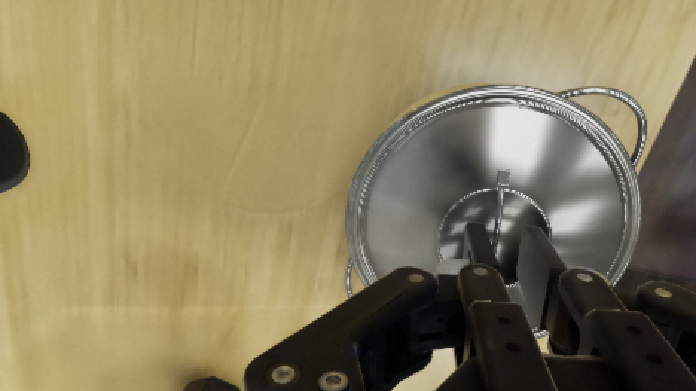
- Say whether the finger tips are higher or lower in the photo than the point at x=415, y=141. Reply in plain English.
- In the photo, the finger tips appear lower than the point at x=415, y=141.
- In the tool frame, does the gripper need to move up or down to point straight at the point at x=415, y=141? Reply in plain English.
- For pointing at the point at x=415, y=141, the required vertical shift in the tool frame is up.
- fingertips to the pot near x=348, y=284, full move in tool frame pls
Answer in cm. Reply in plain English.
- Measured from the fingertips in the gripper frame, the pot near x=348, y=284 lies 6.5 centimeters to the left, 3.9 centimeters down and 3.2 centimeters forward.
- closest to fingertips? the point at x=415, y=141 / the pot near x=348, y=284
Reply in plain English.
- Of the point at x=415, y=141 and the pot near x=348, y=284, the one with less distance to the fingertips is the point at x=415, y=141.
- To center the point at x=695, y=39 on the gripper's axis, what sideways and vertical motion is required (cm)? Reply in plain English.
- To center the point at x=695, y=39 on the tool axis, the gripper moves 9.4 centimeters to the right and 7.6 centimeters up.
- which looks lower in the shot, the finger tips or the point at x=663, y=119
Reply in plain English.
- The finger tips are lower in the shot.
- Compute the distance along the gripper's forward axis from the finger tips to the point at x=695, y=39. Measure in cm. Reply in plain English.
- The gripper's remaining advance to be level with the point at x=695, y=39 is 7.2 centimeters.
